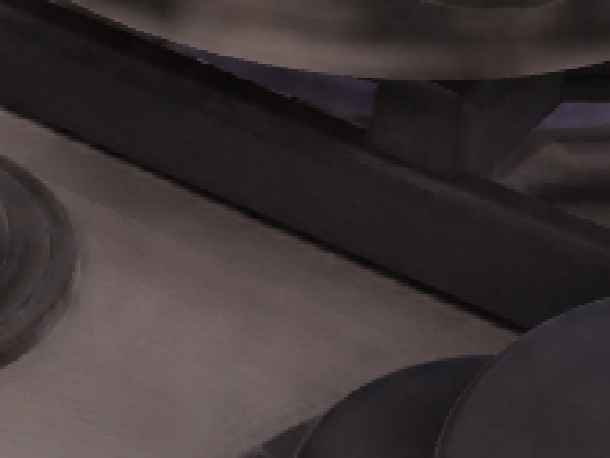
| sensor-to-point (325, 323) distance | 196 millimeters |
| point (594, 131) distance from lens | 235 millimeters |
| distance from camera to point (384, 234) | 204 millimeters |
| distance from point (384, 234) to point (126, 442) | 40 millimeters |
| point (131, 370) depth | 186 millimeters |
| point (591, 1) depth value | 194 millimeters |
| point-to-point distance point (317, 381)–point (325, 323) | 10 millimeters |
